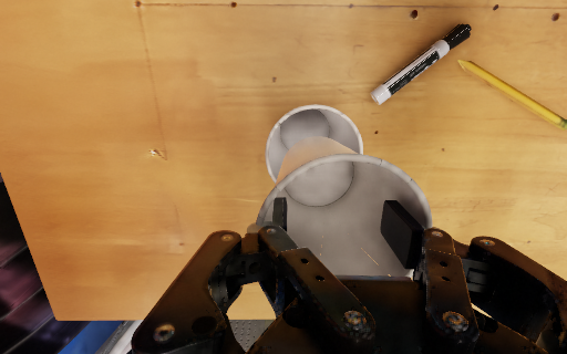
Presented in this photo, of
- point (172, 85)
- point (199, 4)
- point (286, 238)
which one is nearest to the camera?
point (286, 238)

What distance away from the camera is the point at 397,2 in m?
0.311

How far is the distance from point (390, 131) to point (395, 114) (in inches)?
0.83

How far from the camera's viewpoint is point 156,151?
36.7cm

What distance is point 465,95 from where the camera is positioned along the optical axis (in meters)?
0.348

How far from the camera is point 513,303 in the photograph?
0.105 meters

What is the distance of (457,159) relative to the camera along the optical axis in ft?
1.239

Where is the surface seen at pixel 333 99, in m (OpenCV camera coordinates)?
(0.061, -0.094, 0.347)

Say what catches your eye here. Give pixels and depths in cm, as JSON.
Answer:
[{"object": "yellow pencil", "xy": [536, 105], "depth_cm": 34.9}]

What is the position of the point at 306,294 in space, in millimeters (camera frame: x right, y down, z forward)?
(7, 35, 85)

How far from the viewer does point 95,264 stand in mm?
430

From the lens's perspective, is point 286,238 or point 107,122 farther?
point 107,122

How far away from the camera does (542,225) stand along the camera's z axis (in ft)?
1.365

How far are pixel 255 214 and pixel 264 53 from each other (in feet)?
0.682

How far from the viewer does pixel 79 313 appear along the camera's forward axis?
0.464m

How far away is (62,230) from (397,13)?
0.516m

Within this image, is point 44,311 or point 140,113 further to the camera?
point 44,311

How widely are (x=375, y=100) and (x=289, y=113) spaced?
148 millimetres
